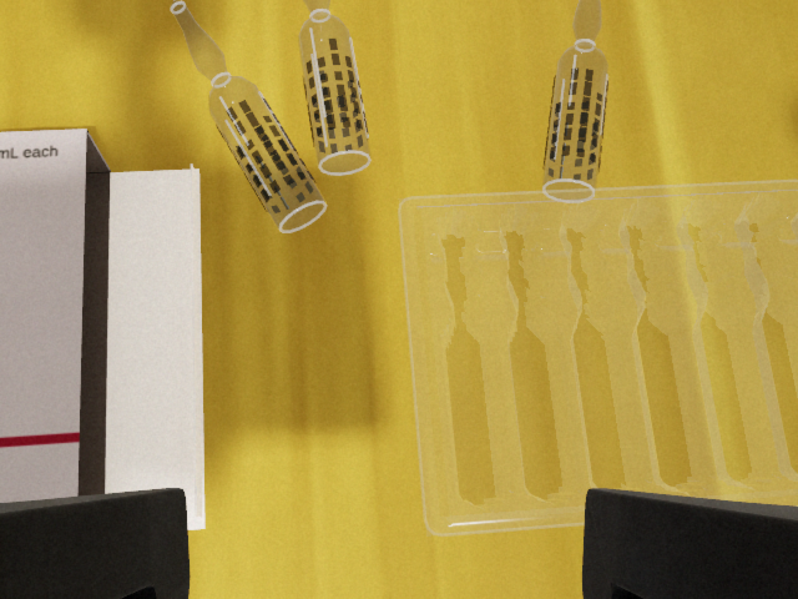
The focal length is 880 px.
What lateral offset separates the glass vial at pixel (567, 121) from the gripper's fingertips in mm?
right by 53
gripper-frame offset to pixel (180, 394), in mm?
left by 60; down by 23; forward by 133
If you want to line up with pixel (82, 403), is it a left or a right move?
left
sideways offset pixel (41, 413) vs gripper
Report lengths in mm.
left by 87
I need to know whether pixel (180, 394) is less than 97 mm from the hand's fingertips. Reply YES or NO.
NO
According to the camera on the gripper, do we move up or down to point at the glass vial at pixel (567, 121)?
up
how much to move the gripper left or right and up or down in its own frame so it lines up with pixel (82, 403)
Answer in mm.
left by 86; down by 25
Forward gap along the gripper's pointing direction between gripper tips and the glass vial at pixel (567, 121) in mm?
167
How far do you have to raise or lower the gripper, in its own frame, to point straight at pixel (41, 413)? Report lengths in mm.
down by 19
